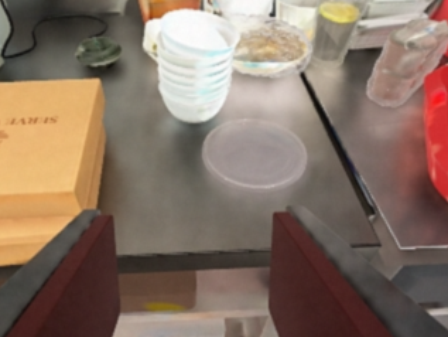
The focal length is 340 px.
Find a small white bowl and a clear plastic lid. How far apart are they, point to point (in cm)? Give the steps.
Small white bowl: at (177, 36), depth ~ 49.2 cm
Clear plastic lid: at (248, 143), depth ~ 49.6 cm
Offset in the image plane ~ 18.6 cm
Depth offset = 49.6 - 49.2 = 0.4 cm
Distance = sqrt(offset in the image plane**2 + depth offset**2) = sqrt(18.6**2 + 0.4**2) = 18.6 cm
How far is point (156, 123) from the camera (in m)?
0.535
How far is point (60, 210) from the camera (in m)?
0.354
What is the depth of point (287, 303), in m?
0.060
